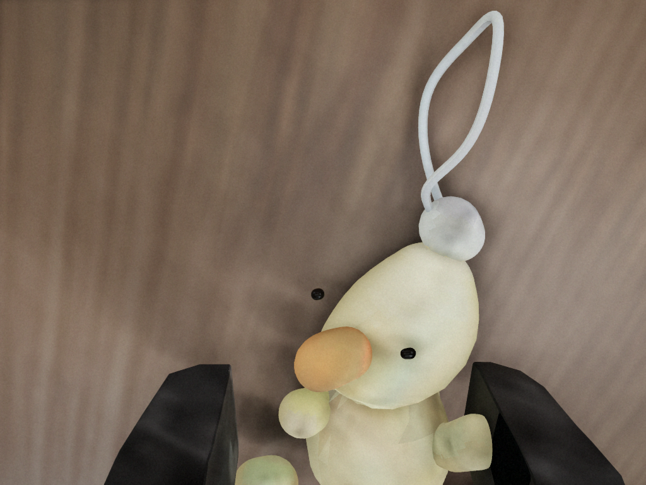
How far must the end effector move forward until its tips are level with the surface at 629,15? 1.3 cm
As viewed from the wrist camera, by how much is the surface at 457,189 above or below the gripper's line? Up 4.5 cm
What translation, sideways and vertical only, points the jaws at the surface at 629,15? Right 4.9 cm and up 7.9 cm
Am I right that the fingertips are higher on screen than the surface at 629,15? No
